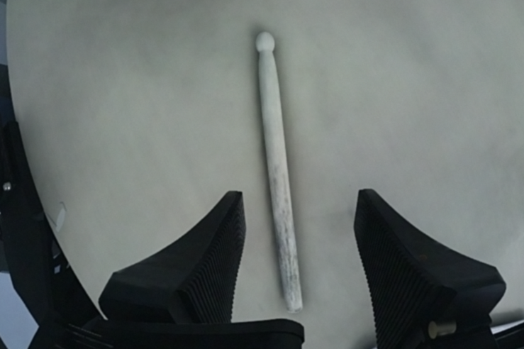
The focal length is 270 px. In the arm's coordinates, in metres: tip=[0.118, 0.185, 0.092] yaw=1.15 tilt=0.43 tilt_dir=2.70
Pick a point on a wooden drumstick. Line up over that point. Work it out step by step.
Wooden drumstick: pixel (276, 123)
Where the gripper would land: (296, 184)
Offset right in the picture ≈ -0.015 m
Offset up in the picture ≈ 0.045 m
Picture right, in the arm's axes = (cos(yaw), sin(yaw)) = (cos(1.15), sin(1.15)) = (0.408, 0.913)
Picture up, in the arm's axes = (-sin(yaw), cos(yaw)) = (-0.913, 0.408)
Move = offset right · picture right + offset up · picture up = -0.015 · (0.408, 0.913) + 0.045 · (-0.913, 0.408) = (-0.047, 0.005) m
Goal = tip + move = (0.118, 0.185) + (-0.047, 0.005) = (0.071, 0.190) m
Distance to move = √((-0.047)² + 0.005²) = 0.047 m
Lined up already (within 0.02 m)? 0.047 ≥ 0.02, so no
